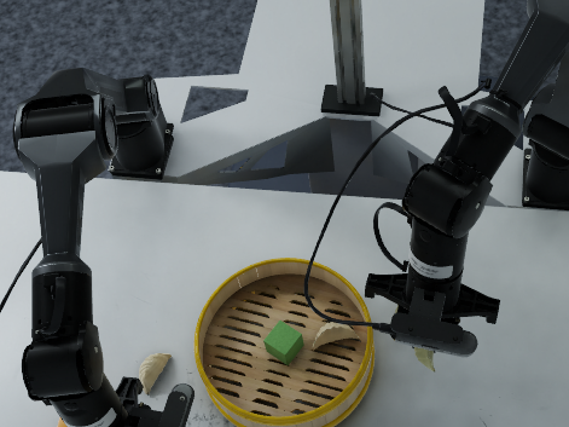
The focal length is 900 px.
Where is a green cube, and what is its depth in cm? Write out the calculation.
Pixel: (290, 339)
Endpoints: (270, 332), (297, 353)
Span in pixels = sqrt((297 - 270)**2 + (353 - 332)**2) = 34 px
Actual span ~ 4.2 cm
Distance = focal length * actual span / span in pixels = 900 * 4.2 / 34 = 111.2 cm
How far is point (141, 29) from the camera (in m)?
2.504
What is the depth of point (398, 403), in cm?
109.7
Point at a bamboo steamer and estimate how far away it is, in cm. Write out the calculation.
Pixel: (294, 425)
Endpoints: (218, 286), (343, 420)
Span in pixels = sqrt((343 - 218)**2 + (420 - 286)**2) = 183 px
Actual span ~ 22.9 cm
Distance = focal length * actual span / span in pixels = 900 * 22.9 / 183 = 112.6 cm
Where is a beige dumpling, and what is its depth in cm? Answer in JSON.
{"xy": [154, 370], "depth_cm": 112.4}
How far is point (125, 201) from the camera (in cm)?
128.8
